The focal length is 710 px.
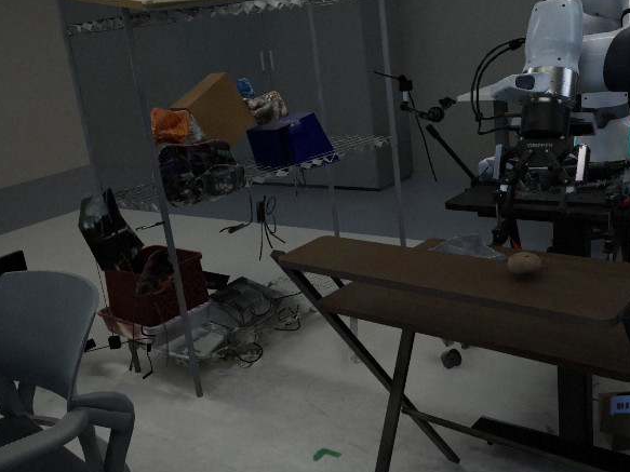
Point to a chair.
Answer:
[34,341]

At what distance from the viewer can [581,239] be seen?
66.68 inches

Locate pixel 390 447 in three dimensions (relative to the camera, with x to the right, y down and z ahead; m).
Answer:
(0.179, 0.502, 1.676)

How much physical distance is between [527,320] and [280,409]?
1.357 meters

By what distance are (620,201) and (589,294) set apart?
63.2 centimetres

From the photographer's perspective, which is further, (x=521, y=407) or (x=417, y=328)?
(x=521, y=407)

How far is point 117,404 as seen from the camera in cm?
130.6

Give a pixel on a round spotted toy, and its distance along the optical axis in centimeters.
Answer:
(527, 261), 109.6 centimeters

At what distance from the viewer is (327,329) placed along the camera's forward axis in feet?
9.911

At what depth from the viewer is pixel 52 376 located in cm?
149.2

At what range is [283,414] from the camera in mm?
2410

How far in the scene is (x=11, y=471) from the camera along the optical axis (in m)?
1.421

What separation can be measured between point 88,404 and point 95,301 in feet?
0.620

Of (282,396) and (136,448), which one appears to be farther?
(282,396)

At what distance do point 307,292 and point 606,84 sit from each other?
0.678 m

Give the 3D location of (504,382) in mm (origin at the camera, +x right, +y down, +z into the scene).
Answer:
(648, 504, 2429)

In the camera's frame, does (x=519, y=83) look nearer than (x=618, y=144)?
Yes

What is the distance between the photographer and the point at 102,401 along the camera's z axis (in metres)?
1.284

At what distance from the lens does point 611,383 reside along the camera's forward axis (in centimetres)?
234.0
